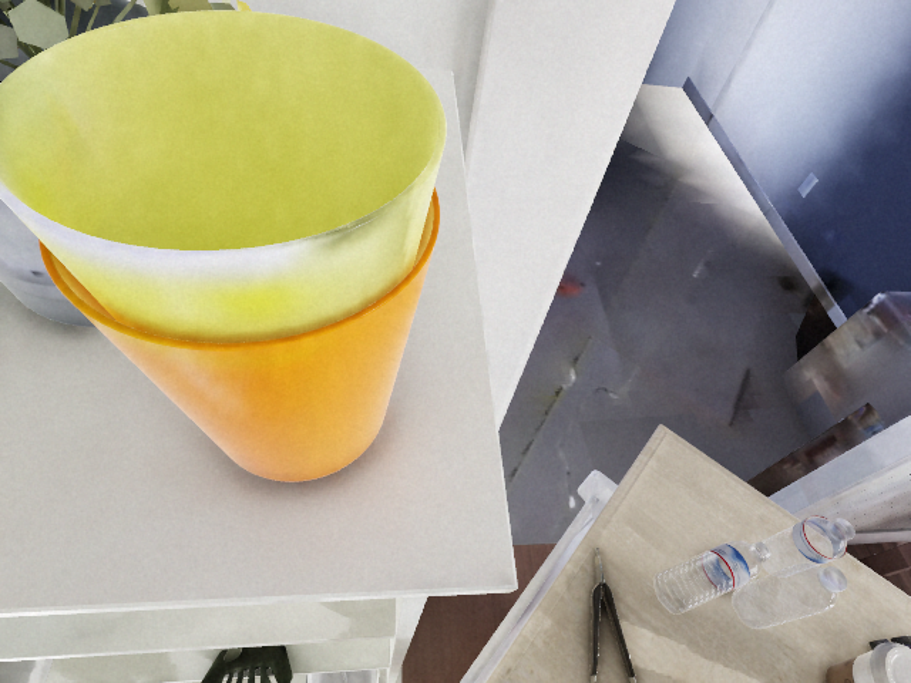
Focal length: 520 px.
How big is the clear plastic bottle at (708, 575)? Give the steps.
Actual size ≈ 19.5 cm
Endpoints: (657, 598), (764, 550)
Size in the image = √((764 − 657)² + (598 − 550)²) = 117 px
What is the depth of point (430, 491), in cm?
16.6
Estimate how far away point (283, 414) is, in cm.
11.2
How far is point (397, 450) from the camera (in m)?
0.17
